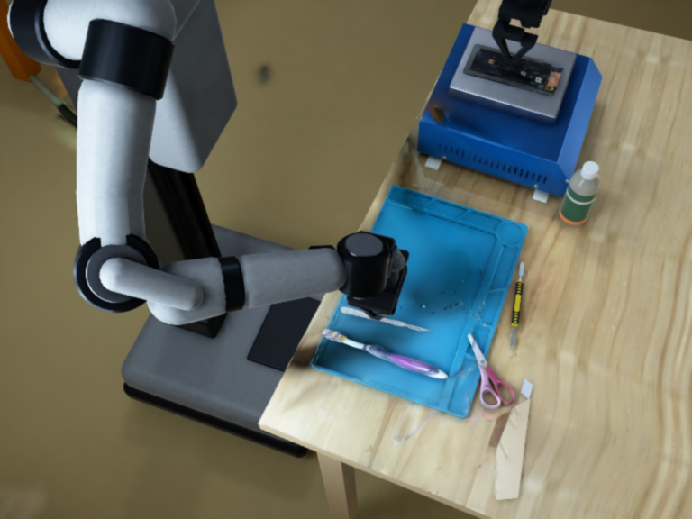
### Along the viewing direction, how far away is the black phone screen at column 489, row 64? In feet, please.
Approx. 4.3 feet

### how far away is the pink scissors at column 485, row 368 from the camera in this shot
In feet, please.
Approx. 3.7 feet

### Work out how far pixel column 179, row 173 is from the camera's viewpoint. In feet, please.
Approx. 4.7 feet

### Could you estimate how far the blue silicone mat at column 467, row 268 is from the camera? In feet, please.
Approx. 4.0 feet

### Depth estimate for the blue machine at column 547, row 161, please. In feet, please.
Approx. 4.0 feet

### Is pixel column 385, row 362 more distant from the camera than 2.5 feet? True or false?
True

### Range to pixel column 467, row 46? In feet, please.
Approx. 4.4 feet

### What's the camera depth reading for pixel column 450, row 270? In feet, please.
Approx. 4.0 feet

